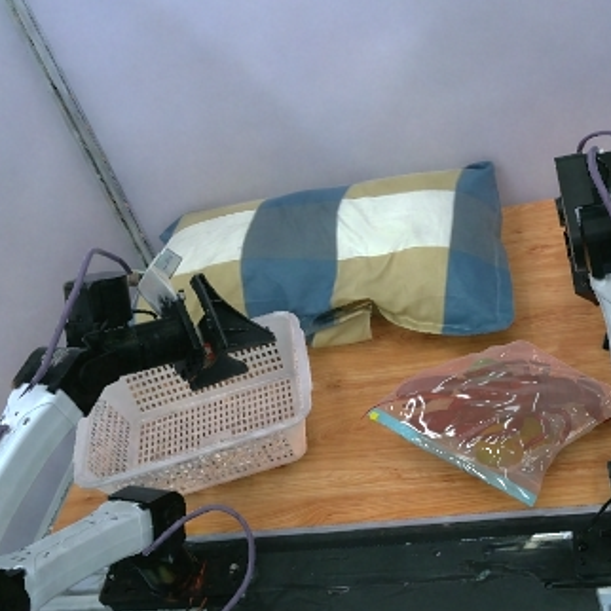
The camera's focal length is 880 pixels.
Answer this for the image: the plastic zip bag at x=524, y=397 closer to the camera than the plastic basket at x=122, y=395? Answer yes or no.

yes

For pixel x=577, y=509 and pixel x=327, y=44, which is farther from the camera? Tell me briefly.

It's pixel x=327, y=44.

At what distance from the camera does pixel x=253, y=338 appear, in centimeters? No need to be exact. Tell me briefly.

108 cm, roughly.

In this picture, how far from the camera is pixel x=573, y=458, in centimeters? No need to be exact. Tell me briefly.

Its depth is about 114 cm.

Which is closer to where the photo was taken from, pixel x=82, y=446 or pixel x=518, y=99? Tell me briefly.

Pretty sure it's pixel x=82, y=446.

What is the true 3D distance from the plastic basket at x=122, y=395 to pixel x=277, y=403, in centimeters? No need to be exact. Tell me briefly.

Looks like 26 cm.

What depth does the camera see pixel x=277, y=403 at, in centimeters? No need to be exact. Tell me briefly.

140 cm, roughly.

